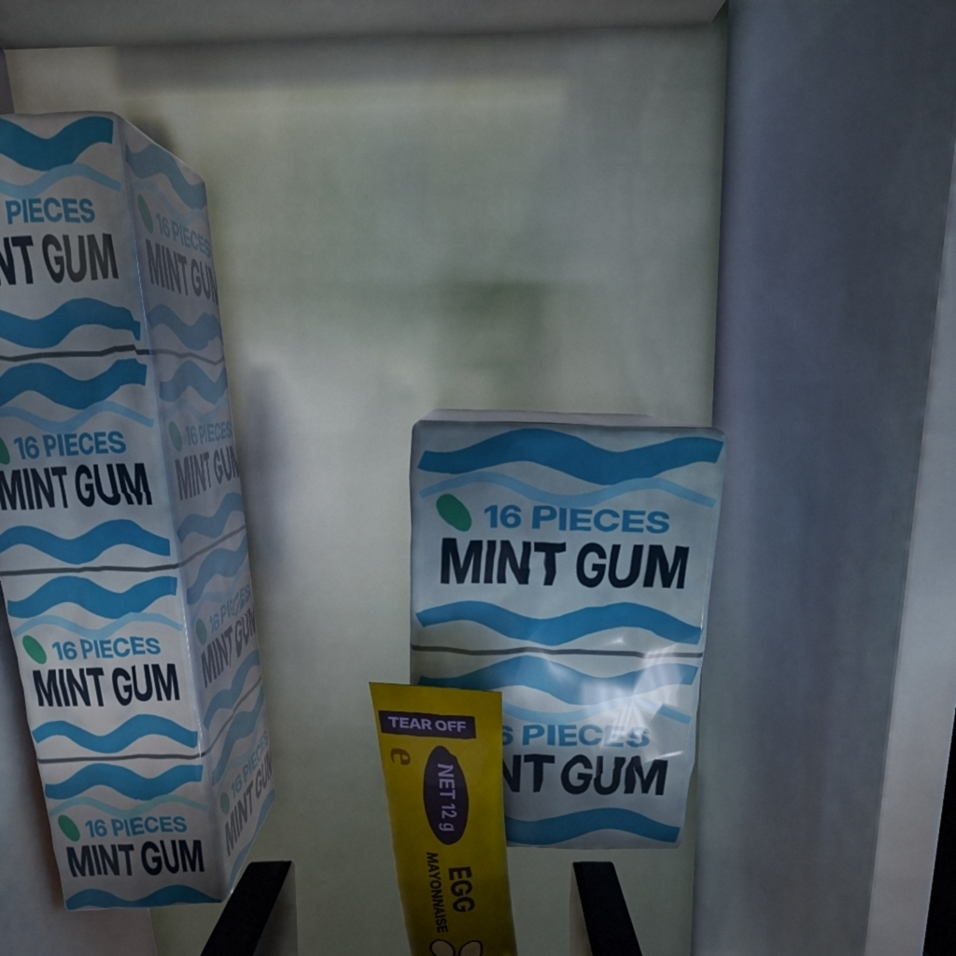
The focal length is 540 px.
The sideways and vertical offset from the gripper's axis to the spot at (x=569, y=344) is 3.8 centimetres right and 10.4 centimetres up.
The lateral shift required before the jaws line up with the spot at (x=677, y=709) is 5.7 centimetres right.
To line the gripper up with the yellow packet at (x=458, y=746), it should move 0.3 centimetres right and 0.8 centimetres up.
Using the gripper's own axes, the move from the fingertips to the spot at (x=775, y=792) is 9.0 centimetres right, 2.2 centimetres down and 5.5 centimetres forward.
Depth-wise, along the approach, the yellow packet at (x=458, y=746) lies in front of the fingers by 3.0 centimetres.
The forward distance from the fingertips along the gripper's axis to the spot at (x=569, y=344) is 9.8 centimetres.
